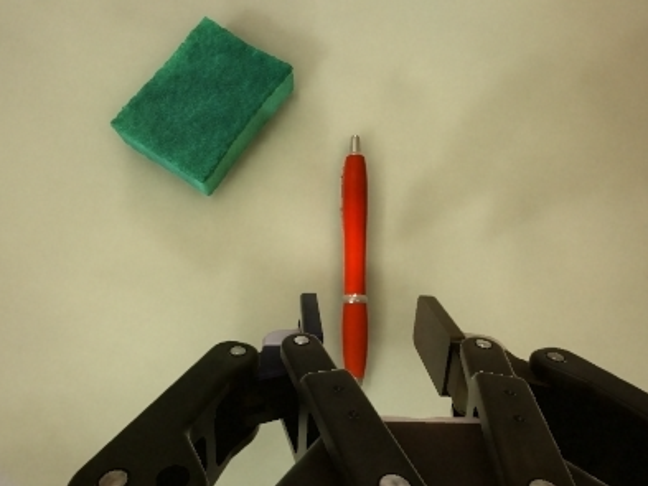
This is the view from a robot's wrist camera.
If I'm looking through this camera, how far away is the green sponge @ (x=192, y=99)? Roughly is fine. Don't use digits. Twenty-one centimetres.
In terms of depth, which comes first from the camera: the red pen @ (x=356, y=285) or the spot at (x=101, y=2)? The red pen @ (x=356, y=285).
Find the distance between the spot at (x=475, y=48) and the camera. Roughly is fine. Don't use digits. Twenty-five centimetres.
